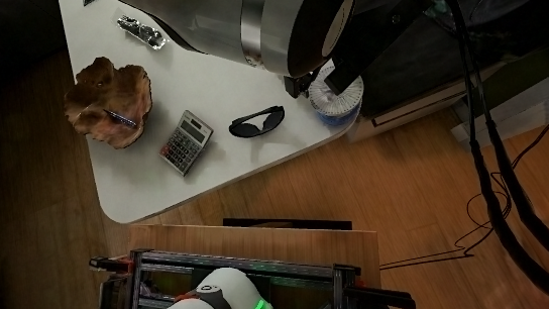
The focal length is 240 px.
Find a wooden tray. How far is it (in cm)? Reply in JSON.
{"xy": [121, 91], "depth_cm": 71.2}
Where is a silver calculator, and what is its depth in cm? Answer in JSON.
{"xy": [180, 150], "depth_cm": 63.2}
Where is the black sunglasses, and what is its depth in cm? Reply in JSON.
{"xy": [252, 131], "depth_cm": 60.2}
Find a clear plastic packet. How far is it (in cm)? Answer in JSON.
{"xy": [140, 30], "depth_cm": 71.6}
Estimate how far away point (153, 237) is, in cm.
62.9
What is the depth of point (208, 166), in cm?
62.4
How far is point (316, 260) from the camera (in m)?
0.51
